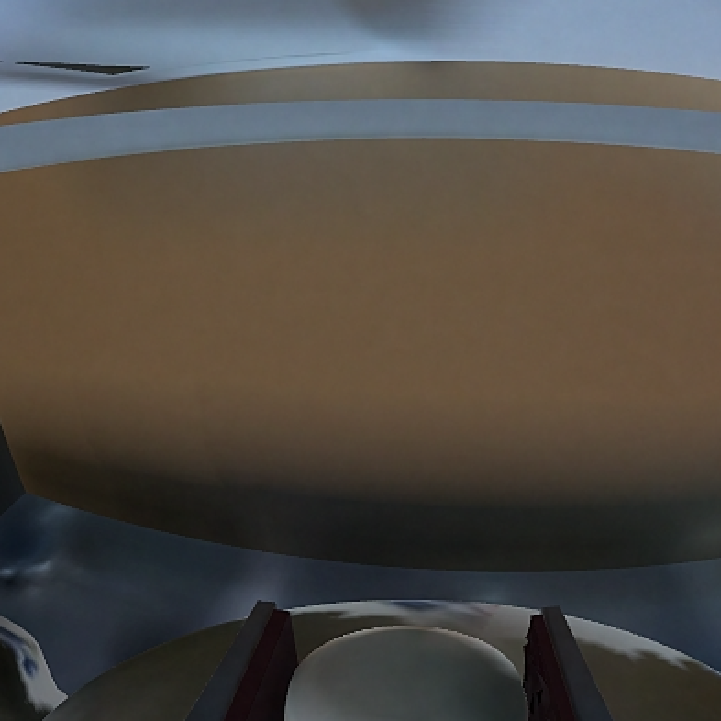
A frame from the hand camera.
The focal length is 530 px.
What is the vertical displacement of the lid at (2, 665) from the gripper axis in the tool frame? Down 6.1 centimeters
Is the lid at (2, 665) sitting left or right of the fingertips? Left
how far ahead of the gripper tips is the lid at (2, 665) along its axis 2.0 centimeters
